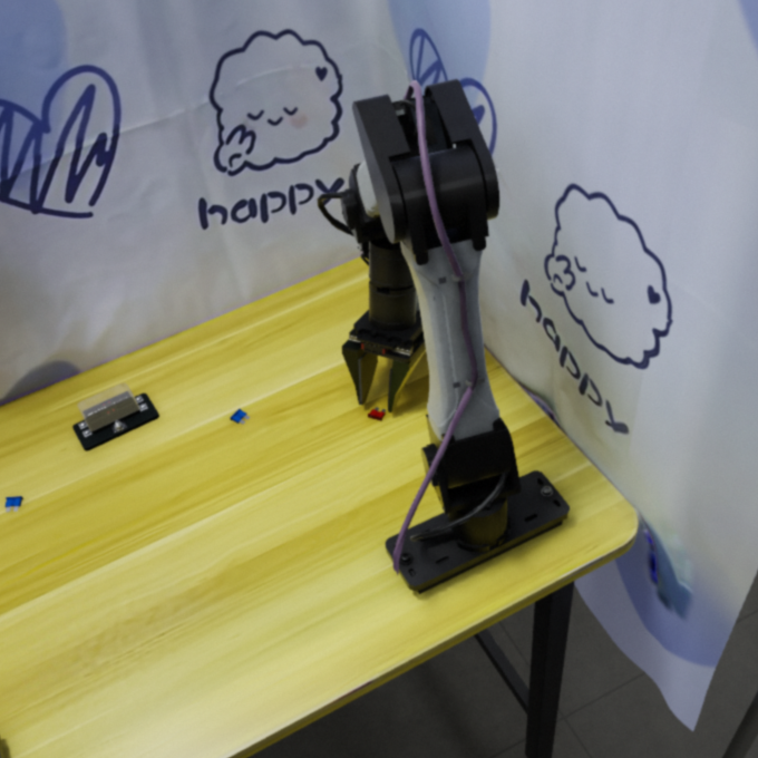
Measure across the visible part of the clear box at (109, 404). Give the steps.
Real size ≈ 6.6 cm
Edges: (83, 417), (133, 394)
Apparent size = √((133 - 83)² + (417 - 394)²) = 55 px
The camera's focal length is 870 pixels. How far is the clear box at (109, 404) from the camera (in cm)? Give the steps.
Distance = focal length · real size / apparent size = 870 · 6.6 / 55 = 104.4 cm
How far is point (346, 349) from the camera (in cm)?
105.0
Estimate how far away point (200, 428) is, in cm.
110.1
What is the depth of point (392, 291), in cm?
100.3
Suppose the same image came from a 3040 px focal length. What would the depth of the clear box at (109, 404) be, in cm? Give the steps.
Distance = focal length · real size / apparent size = 3040 · 6.6 / 55 = 364.8 cm
